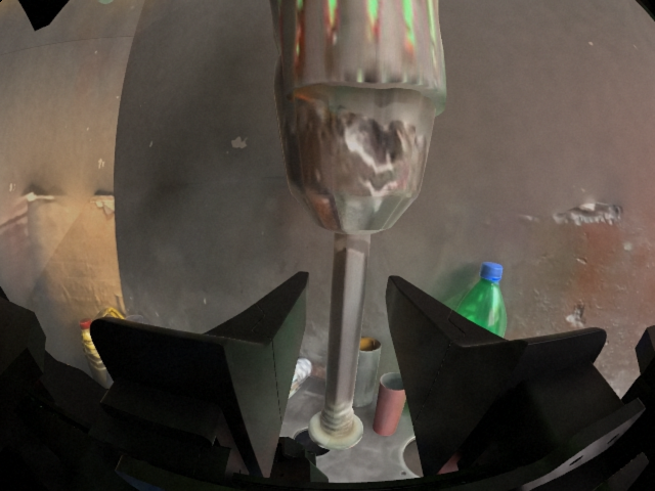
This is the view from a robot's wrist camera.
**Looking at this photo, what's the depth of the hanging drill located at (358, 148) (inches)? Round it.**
Approx. 3 inches.

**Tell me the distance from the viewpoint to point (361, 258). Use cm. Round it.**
Approx. 10 centimeters.

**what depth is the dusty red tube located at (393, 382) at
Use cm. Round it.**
Approx. 38 centimeters.

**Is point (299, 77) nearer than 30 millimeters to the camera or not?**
No.

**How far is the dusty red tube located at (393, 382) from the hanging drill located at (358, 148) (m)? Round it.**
Approx. 0.40 meters.

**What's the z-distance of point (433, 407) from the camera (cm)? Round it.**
Approx. 6 centimeters.

